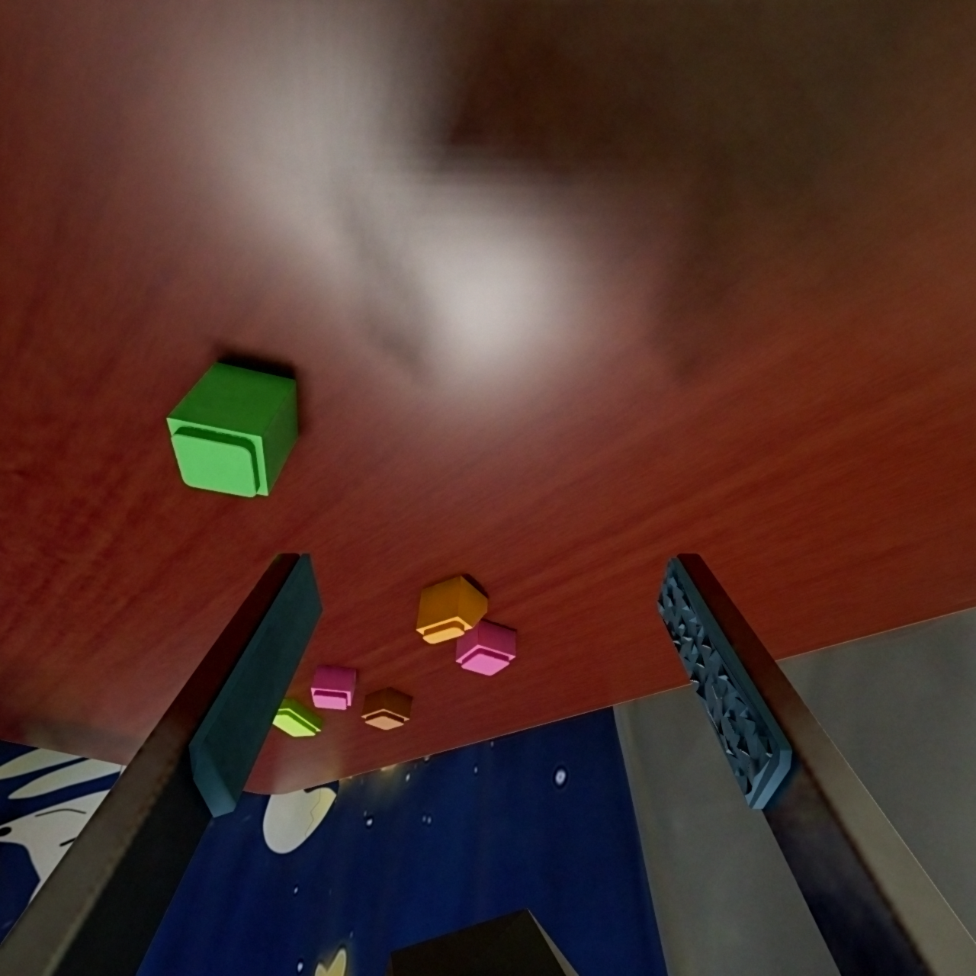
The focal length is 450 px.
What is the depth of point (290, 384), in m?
0.19
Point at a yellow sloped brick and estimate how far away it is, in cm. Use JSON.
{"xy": [452, 602], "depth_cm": 27.7}
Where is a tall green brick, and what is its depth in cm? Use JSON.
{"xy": [233, 409], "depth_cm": 16.9}
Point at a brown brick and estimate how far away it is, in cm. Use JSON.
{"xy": [390, 704], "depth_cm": 40.7}
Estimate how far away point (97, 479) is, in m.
0.23
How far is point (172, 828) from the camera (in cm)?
7.2
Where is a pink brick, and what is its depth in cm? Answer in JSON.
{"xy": [489, 658], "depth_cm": 31.6}
